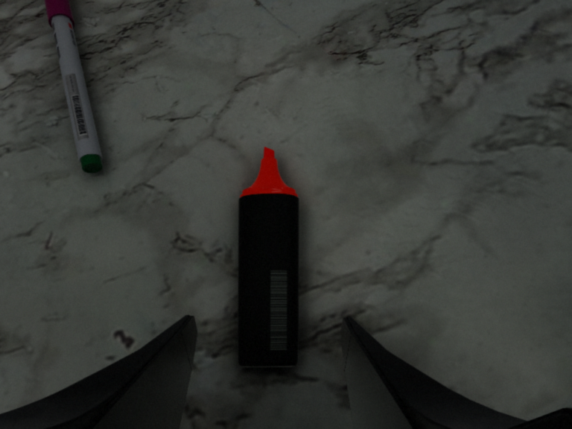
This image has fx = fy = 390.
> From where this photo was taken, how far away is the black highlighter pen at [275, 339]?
151 mm
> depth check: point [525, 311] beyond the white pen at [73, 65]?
no
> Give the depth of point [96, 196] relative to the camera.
189 mm
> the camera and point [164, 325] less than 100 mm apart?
no
